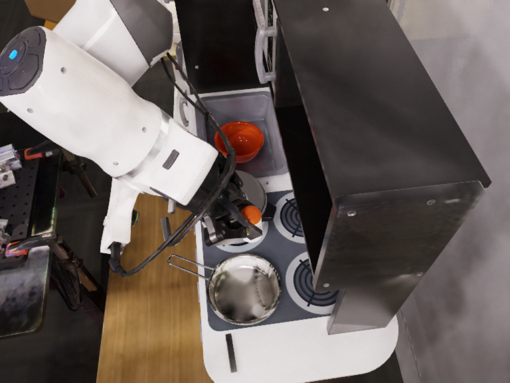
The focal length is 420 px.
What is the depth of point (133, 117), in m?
0.398
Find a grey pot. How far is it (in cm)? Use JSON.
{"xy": [265, 216], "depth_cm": 73.7}
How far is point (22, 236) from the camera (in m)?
0.863
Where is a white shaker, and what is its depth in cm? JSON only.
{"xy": [256, 216], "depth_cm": 57.0}
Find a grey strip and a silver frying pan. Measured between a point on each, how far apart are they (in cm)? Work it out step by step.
Grey strip: pixel (230, 342), depth ~ 66.4 cm
Silver frying pan: pixel (231, 286), depth ~ 72.0 cm
Offset in the image plane ~ 7.4 cm
Depth offset = 72.0 - 66.4 = 5.6 cm
Total distance = sqrt(offset in the image plane**2 + depth offset**2) = sqrt(7.4**2 + 5.6**2) = 9.3 cm
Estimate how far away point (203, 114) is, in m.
0.509
